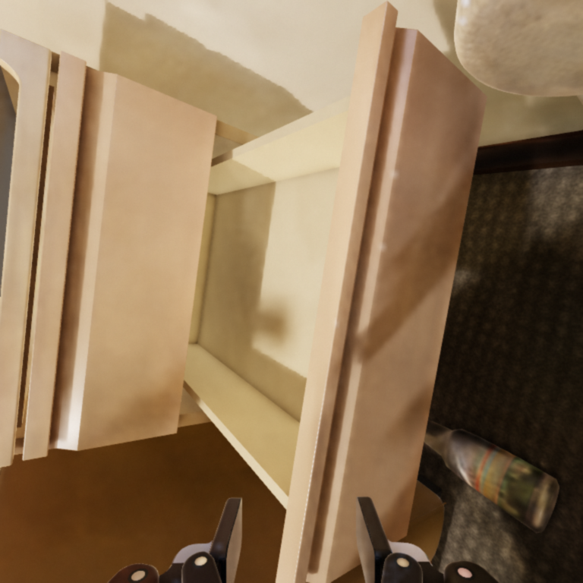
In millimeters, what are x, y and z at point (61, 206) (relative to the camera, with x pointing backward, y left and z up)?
(-309, 216, 79)

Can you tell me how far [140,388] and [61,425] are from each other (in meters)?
0.081

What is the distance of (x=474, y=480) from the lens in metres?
0.560

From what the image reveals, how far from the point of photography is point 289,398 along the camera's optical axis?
422 millimetres

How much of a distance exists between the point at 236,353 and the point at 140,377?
0.627ft

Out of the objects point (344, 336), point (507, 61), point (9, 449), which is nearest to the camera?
point (507, 61)

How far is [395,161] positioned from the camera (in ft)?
0.710

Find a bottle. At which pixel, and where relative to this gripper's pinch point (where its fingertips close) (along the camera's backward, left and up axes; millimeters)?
(477, 461), offset (-402, -312, -182)

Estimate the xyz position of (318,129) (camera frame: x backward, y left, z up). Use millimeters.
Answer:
(-288, -24, 142)

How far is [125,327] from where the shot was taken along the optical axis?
356 millimetres

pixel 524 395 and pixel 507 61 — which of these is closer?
pixel 507 61

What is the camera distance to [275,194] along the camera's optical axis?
485 millimetres

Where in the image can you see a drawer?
(86, 336)

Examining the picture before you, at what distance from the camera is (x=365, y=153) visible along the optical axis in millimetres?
199

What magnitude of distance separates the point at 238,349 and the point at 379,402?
0.333m

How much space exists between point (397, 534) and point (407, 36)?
383 millimetres

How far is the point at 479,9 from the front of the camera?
0.236 ft

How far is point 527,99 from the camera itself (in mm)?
392

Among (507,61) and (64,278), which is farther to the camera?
(64,278)
